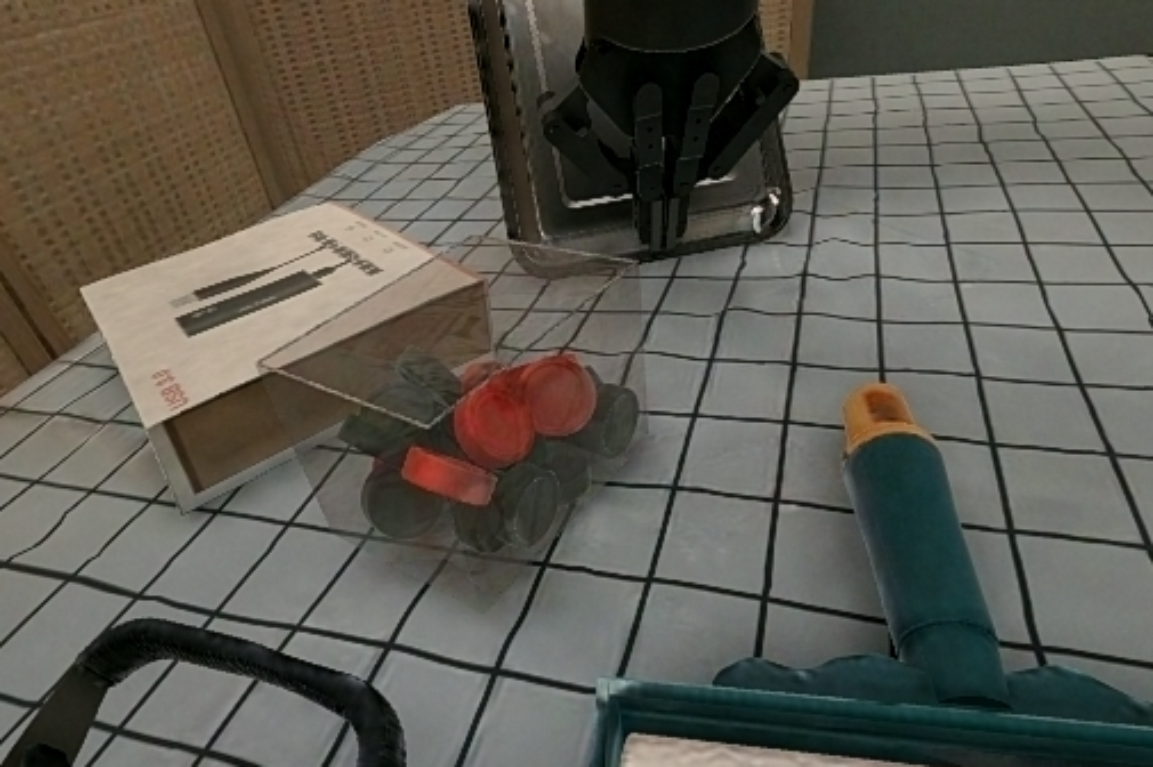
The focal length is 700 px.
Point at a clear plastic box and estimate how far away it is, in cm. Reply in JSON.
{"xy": [494, 430], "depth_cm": 21.3}
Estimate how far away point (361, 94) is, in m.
1.156
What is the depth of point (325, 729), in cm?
20.9
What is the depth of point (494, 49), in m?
0.431
